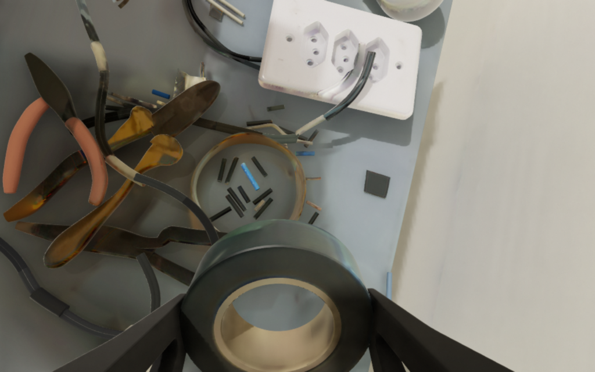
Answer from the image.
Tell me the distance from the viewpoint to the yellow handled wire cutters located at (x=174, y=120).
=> roughly 215 millimeters
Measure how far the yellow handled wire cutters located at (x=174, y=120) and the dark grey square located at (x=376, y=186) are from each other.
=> roughly 165 millimeters
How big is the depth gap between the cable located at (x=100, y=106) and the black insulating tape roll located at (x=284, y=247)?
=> roughly 122 millimeters
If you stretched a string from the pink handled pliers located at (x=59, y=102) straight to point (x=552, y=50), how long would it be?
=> roughly 576 millimeters
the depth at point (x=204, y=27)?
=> roughly 239 millimeters
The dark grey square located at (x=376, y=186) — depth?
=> roughly 249 millimeters
